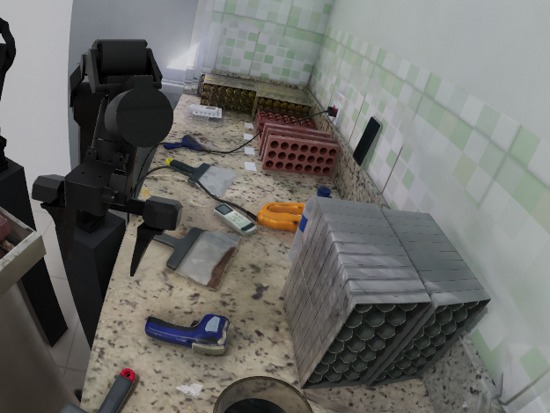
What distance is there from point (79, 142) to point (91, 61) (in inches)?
13.96

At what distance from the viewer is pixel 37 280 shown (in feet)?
3.663

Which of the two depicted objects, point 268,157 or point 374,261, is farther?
point 268,157

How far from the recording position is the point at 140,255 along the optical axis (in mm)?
376

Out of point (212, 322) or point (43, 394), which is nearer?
point (212, 322)

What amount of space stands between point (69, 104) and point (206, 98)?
3.861ft

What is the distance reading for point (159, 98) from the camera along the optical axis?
0.292m

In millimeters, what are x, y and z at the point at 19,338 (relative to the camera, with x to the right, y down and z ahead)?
(-636, 338, 632)

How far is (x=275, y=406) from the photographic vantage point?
0.509 meters

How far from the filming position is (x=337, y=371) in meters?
0.567

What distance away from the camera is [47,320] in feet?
4.026

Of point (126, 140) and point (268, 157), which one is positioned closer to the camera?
point (126, 140)

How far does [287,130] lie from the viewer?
1291mm

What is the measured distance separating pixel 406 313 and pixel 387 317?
0.111 ft

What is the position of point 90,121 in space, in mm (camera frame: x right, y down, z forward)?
(-351, -154, 559)

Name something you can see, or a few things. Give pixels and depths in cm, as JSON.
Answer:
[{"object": "grey mould", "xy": [324, 290], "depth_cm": 54.0}]

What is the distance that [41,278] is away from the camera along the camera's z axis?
1143 mm

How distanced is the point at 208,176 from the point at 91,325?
64.6cm
